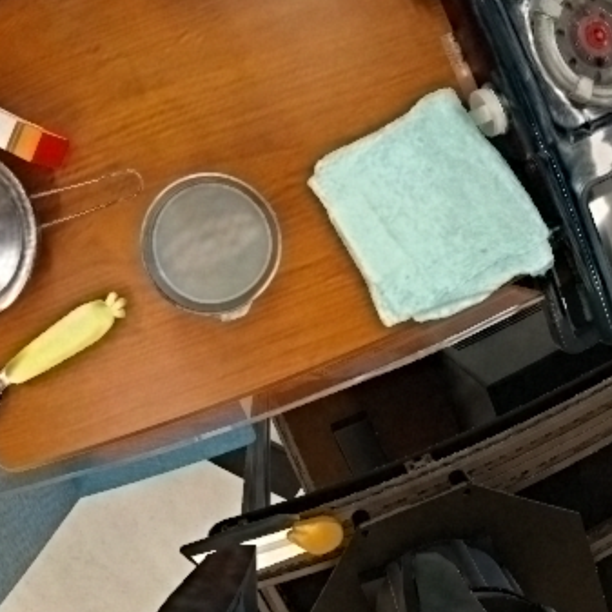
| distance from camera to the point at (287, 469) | 1.07 m |
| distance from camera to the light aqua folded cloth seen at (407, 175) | 0.34 m |
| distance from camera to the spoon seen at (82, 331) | 0.34 m |
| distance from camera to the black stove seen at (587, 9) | 0.30 m |
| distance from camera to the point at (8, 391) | 0.36 m |
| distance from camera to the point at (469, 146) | 0.33 m |
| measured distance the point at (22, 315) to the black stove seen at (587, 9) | 0.40 m |
